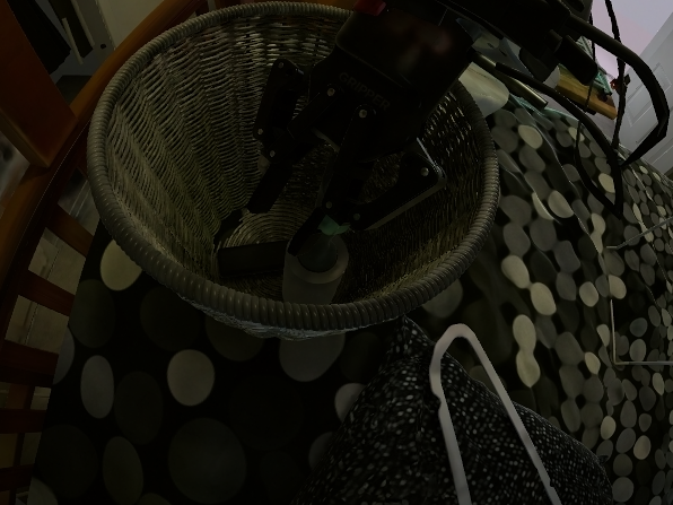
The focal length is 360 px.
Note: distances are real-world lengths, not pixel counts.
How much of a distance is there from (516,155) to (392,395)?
479 mm

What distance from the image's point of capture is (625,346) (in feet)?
1.560

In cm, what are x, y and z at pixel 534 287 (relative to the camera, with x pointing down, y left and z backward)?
(5.2, -29.8, -48.7)

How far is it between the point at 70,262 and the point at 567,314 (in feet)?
5.337

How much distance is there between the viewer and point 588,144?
23.76 inches

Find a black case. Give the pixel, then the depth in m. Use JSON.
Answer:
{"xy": [229, 267], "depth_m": 0.413}

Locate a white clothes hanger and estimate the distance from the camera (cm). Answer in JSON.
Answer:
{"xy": [463, 489], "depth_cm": 26.1}

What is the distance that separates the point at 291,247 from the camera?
233 millimetres

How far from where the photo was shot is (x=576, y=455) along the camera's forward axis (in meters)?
0.305

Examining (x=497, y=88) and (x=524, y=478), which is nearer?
(x=524, y=478)

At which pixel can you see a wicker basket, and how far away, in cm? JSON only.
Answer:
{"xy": [176, 247], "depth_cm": 30.9}

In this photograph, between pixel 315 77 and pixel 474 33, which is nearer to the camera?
pixel 474 33

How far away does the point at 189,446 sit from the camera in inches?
12.85

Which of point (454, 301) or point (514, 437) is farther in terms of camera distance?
point (454, 301)

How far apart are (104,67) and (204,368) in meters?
0.447

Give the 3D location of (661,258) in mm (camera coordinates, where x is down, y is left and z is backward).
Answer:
(8, -661, -527)

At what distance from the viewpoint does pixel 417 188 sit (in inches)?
7.39

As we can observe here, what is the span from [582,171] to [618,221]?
54.0 cm

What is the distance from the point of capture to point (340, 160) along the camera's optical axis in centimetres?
20.1

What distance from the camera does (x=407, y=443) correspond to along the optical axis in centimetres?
29.4
